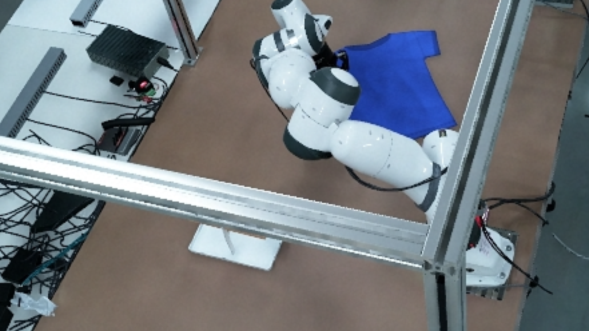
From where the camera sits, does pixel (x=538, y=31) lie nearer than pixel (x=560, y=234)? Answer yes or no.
yes

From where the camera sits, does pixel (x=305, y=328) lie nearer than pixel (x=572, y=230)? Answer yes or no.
yes

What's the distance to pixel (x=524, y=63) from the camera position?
2.59 m

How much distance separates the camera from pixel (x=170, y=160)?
2.59 m

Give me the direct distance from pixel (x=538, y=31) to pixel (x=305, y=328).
1.20 m

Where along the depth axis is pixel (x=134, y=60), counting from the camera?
2.79 m

